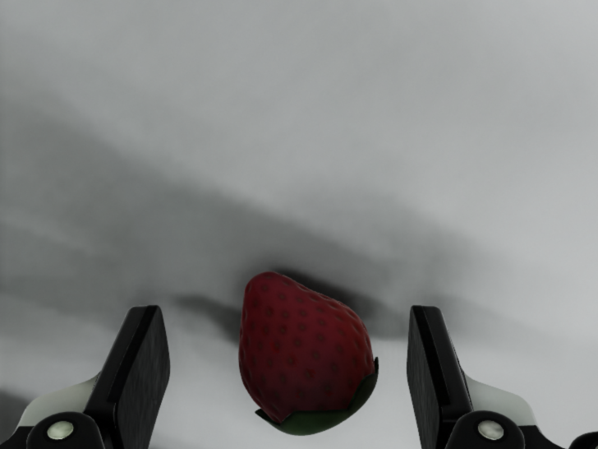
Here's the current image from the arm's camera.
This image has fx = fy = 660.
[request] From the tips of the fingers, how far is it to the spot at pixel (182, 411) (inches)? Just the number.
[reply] 2.1
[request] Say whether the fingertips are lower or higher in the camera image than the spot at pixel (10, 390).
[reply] higher
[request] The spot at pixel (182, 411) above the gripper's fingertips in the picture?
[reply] no
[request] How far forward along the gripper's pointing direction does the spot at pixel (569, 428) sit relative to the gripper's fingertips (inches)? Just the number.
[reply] 0.5
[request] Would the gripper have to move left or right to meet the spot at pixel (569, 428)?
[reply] right
